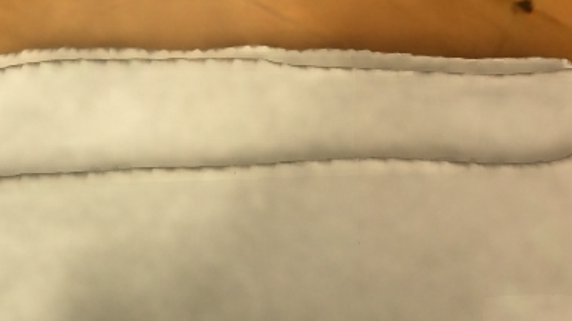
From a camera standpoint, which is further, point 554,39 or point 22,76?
point 554,39

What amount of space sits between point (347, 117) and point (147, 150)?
5.8 centimetres

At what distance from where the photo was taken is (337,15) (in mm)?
179

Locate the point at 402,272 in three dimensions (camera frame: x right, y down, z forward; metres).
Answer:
(0.033, 0.033, 0.173)

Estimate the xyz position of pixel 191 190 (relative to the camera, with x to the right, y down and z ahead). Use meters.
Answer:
(-0.027, 0.008, 0.162)

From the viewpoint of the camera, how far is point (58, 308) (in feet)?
0.53

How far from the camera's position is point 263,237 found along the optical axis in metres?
0.17

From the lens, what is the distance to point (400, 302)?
0.17 m

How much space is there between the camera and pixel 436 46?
18.4 centimetres

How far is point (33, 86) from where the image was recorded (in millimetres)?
158

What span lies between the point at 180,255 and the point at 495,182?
0.298 ft

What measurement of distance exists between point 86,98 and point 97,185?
0.03 m

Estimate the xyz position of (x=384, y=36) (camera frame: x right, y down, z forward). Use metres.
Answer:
(0.028, -0.037, 0.182)

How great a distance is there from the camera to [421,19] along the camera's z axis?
18.3cm

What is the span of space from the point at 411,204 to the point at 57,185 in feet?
0.33

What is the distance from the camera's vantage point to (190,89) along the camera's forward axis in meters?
0.17

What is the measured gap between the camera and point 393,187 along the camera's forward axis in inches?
6.71

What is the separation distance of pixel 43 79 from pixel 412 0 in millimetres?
110

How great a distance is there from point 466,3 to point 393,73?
0.03 m

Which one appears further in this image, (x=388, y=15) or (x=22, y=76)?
(x=388, y=15)
